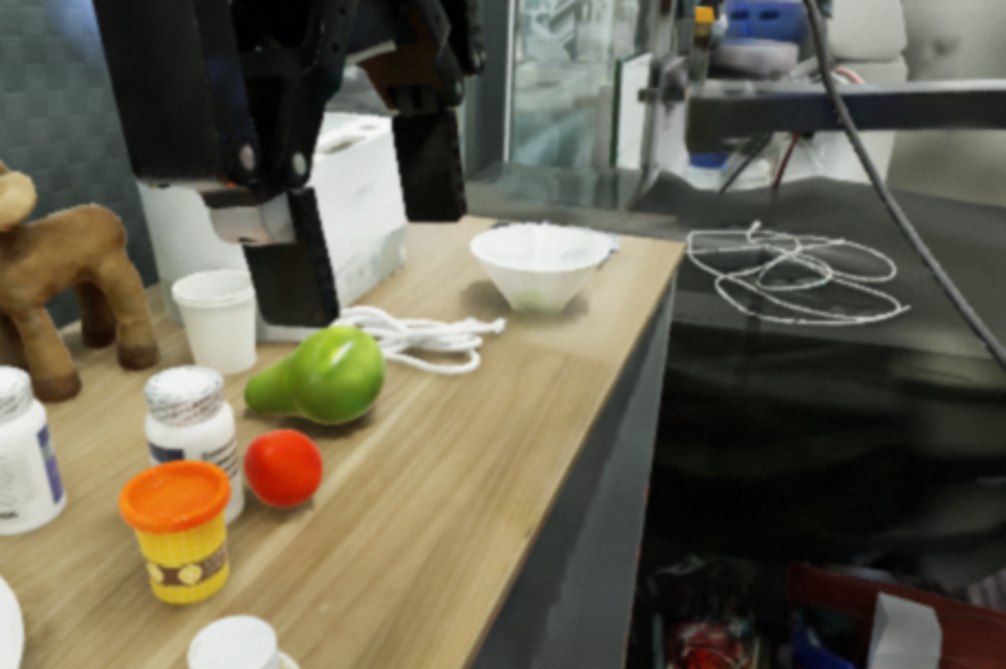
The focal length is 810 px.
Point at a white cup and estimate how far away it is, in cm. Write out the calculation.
Pixel: (216, 293)
Edges: (208, 271), (234, 373)
Size in the image = √((234 - 208)² + (373 - 271)²) = 105 px
Physical size ≈ 8.4 cm
Depth = focal length · physical size / size in the image = 810 · 8.4 / 105 = 64.8 cm
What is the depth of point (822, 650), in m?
1.281
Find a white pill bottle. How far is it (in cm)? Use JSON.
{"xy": [20, 500], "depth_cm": 43.5}
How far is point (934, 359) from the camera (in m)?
0.893
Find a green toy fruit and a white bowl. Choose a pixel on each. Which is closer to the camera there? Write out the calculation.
Green toy fruit: at (329, 381), depth ≈ 51.3 cm
White bowl: at (518, 254), depth ≈ 76.5 cm
Compare the depths: 51.3 < 76.5
Closer: green toy fruit
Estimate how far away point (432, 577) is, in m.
0.414
